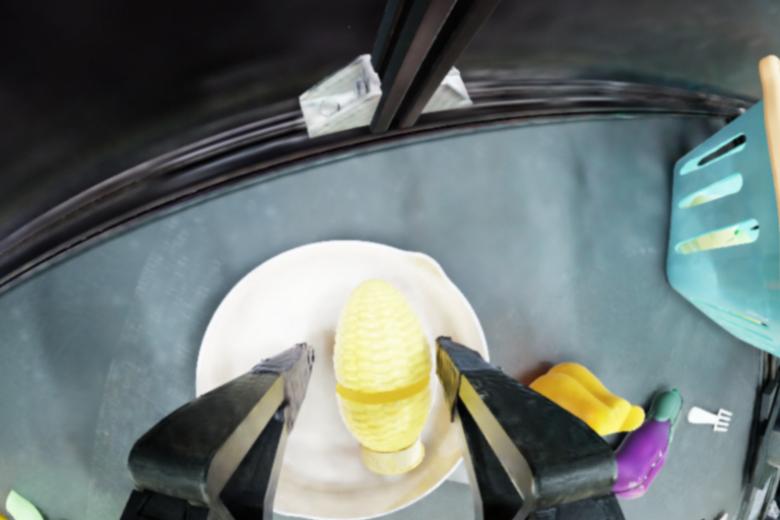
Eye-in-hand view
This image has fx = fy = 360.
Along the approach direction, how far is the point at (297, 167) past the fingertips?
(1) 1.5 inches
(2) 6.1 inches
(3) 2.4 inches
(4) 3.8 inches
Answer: 3
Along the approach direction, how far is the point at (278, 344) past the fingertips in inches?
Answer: 0.5 inches
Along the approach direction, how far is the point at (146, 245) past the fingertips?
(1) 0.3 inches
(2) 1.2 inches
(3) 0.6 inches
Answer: 2
